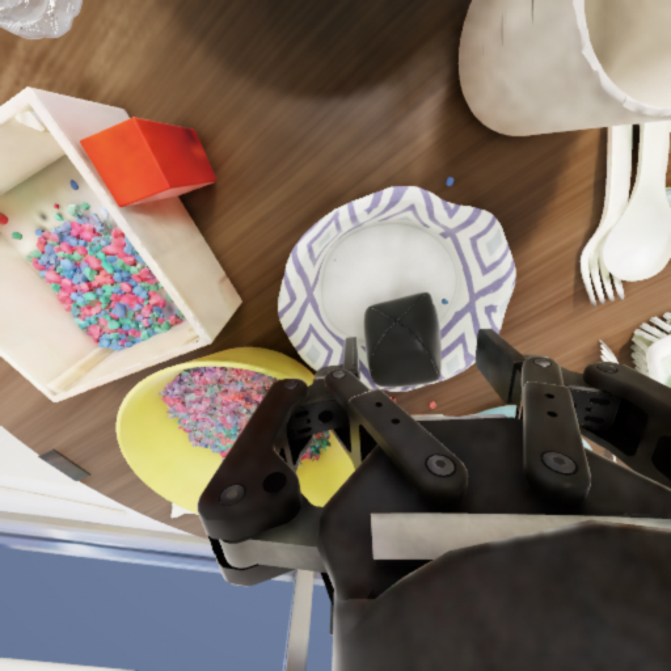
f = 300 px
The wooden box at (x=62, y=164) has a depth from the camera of 7.4in.
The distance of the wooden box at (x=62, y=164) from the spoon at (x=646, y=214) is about 14.1in.
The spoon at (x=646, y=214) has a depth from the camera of 7.2in.
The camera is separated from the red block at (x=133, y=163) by 5.4in.
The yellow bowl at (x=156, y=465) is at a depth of 9.8in.
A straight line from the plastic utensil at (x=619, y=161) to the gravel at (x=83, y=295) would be 14.0in long.
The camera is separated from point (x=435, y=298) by 8.9in.
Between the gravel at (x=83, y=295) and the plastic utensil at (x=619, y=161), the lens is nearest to the plastic utensil.
